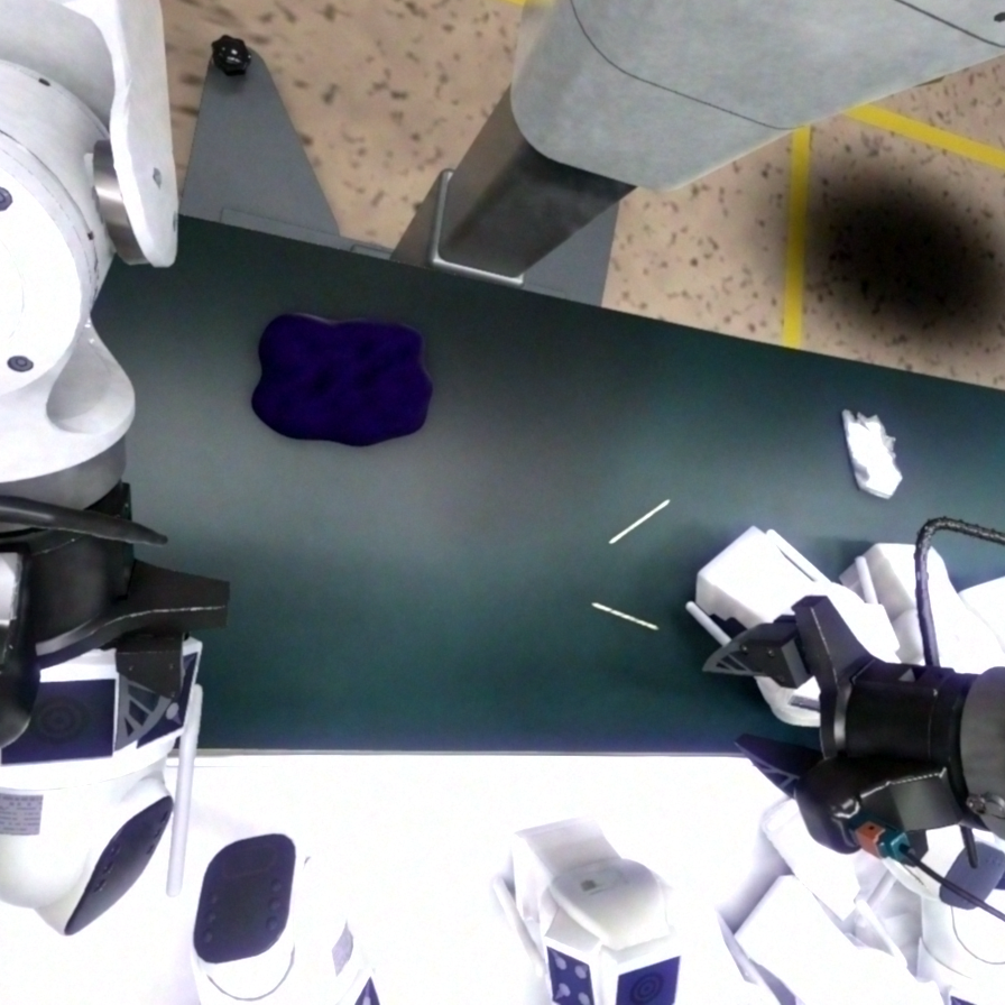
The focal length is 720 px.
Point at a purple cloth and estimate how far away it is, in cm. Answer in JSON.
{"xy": [378, 362], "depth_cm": 60.3}
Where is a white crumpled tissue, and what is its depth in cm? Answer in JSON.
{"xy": [877, 461], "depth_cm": 78.9}
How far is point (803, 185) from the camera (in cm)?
173.7
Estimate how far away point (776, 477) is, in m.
0.760
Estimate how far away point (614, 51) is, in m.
0.352
